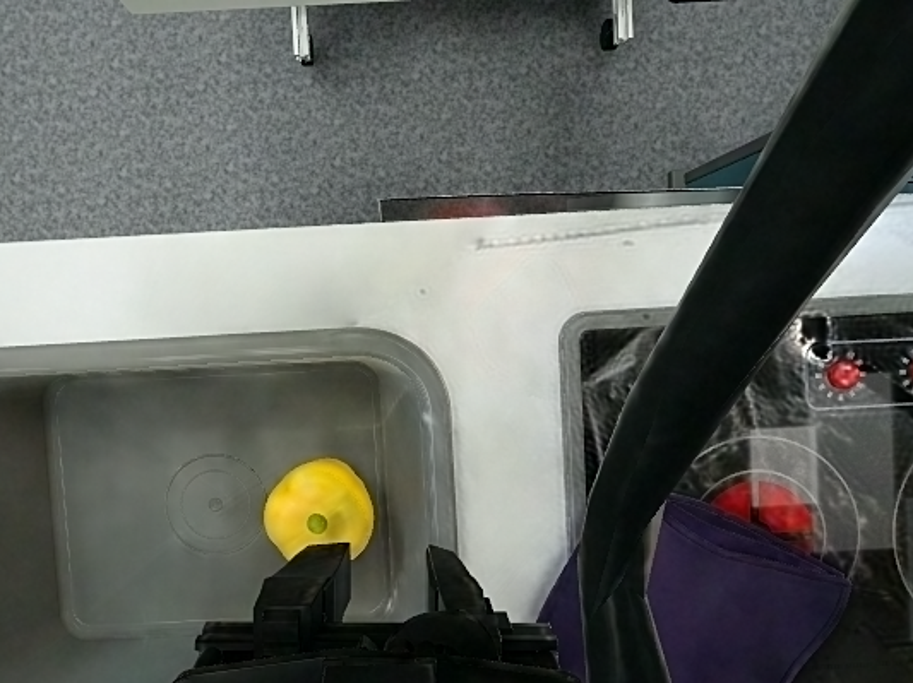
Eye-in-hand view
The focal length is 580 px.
- how far is the yellow bell pepper away from the gripper tips
- I estimate 67 mm.
- Say whether the arm needs to shift left or right to align with the point at [831, 548].
- Should be right.
- Sideways move to line up with the point at [872, 271], please.
- Best guess: 210 mm to the right.
- How far in front of the tool tip does the point at [872, 271] sit along the gripper's pointing direction, ignoring sideways offset?
- 54 mm ahead.
